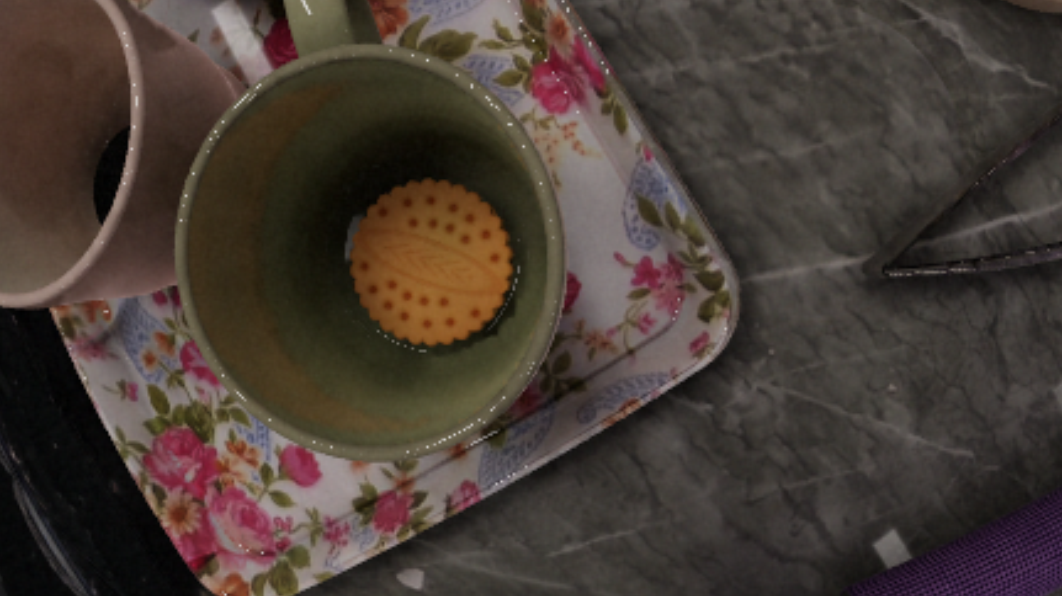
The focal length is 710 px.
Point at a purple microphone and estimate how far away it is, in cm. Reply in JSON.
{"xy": [925, 584], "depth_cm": 19.9}
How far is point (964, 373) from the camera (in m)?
0.233
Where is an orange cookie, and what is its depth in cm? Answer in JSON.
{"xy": [457, 264], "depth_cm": 20.6}
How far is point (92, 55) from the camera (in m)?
0.190
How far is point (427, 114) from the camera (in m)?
0.199
